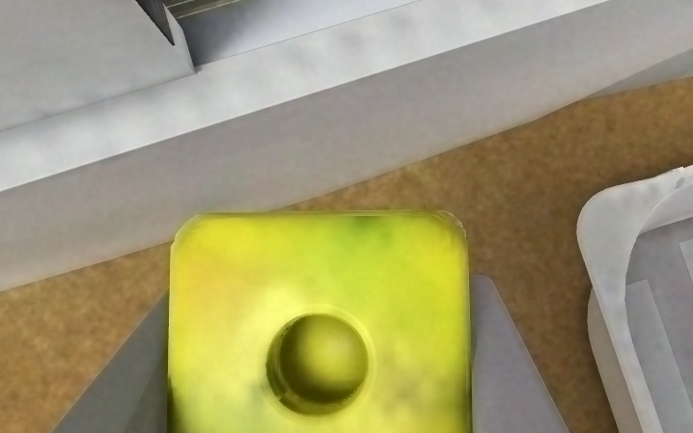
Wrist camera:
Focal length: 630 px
is the spot at pixel column 318, row 249 nearer to camera compared to the spot at pixel column 308, row 14
(A) No
(B) Yes
B
Is it the yellow block near column 368, row 351 or the spot at pixel column 520, row 100 that's closer to the camera?
(A) the spot at pixel column 520, row 100
(B) the yellow block near column 368, row 351
B
Please compute the straight-line distance between the yellow block near column 368, row 351 and the spot at pixel column 58, row 115.
(A) 10.8 cm
(B) 15.6 cm
B
Need depth of the spot at pixel column 238, row 40 from the camera.
(A) 11.4 cm
(B) 6.5 cm
(C) 19.7 cm
C
What's the distance from my viewpoint to the spot at pixel column 47, row 159?
(A) 39.3 cm
(B) 80.2 cm
(C) 19.3 cm
C
Find the real distance, not the image one, between the spot at pixel column 47, row 159 and the spot at pixel column 308, row 14.
(A) 33.8 cm
(B) 8.9 cm
(C) 17.3 cm
B
